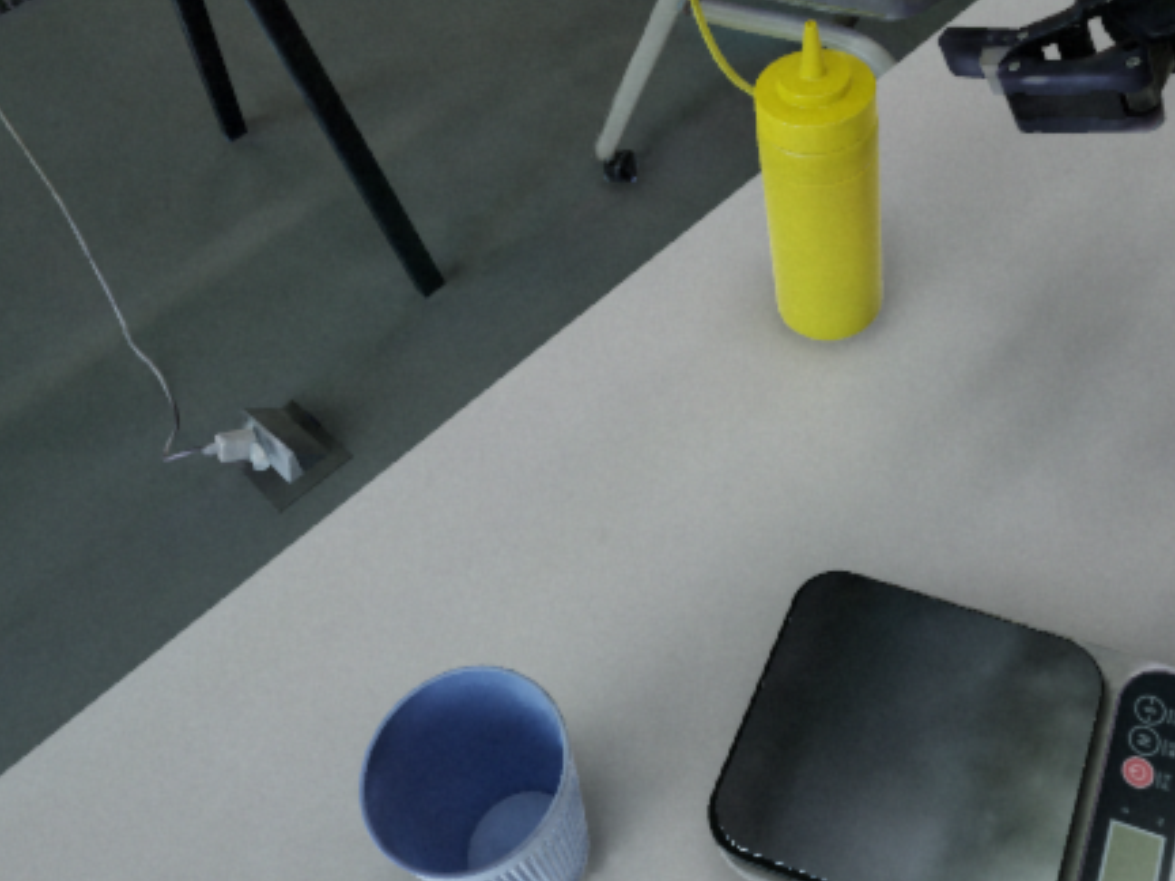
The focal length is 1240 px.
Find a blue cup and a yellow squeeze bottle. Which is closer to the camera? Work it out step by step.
Blue cup: pixel (501, 830), depth ≈ 55.9 cm
Yellow squeeze bottle: pixel (811, 297), depth ≈ 69.8 cm
Compare the depths: 55.9 < 69.8
Answer: blue cup
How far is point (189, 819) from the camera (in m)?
0.58
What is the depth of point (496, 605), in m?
0.64
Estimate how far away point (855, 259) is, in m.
0.68
